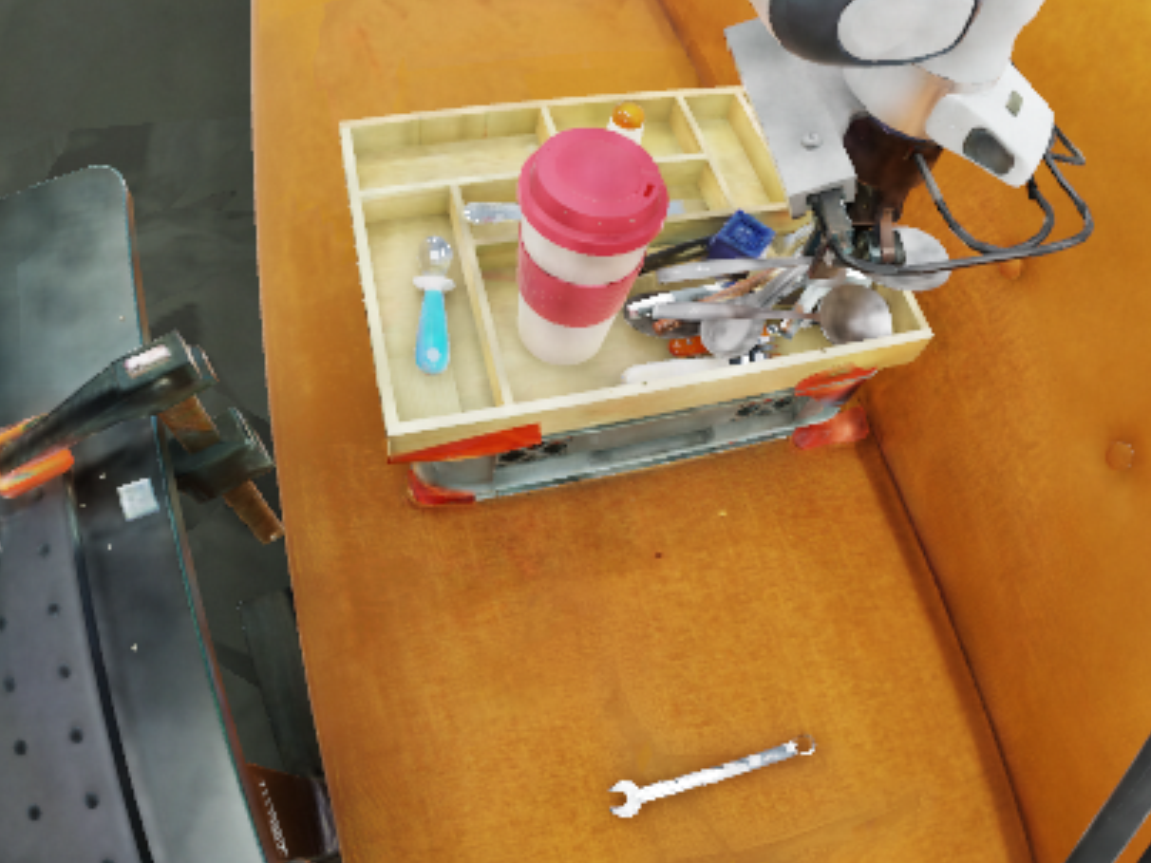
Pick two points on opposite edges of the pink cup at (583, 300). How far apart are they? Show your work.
Actual size ~ 7.2 cm
Edges: (519, 284), (620, 310)
Size in pixels = sqrt((620 - 519)**2 + (310 - 284)**2) = 104 px
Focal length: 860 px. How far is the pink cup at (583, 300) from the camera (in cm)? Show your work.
Distance from the camera = focal length * actual size / size in pixels = 860 * 7.2 / 104 = 59.5 cm
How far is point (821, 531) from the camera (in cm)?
71.3
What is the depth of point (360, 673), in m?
0.645
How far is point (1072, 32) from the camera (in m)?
0.595
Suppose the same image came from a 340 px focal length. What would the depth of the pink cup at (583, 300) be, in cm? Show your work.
Distance from the camera = focal length * actual size / size in pixels = 340 * 7.2 / 104 = 23.5 cm
